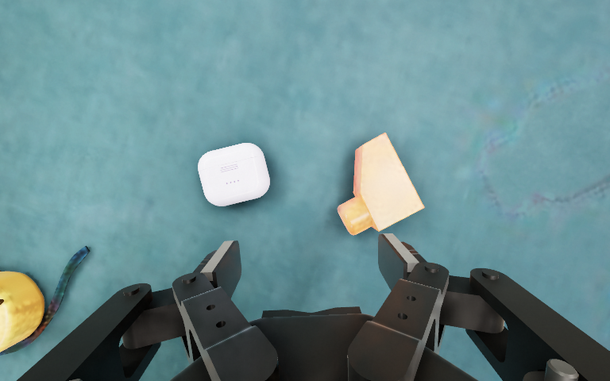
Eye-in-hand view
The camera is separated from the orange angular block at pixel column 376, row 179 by 19.1 cm.
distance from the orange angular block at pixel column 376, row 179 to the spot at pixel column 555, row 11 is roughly 21.0 cm
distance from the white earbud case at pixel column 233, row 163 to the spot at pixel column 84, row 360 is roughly 15.0 cm
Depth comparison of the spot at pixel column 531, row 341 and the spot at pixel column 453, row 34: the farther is the spot at pixel column 453, row 34.
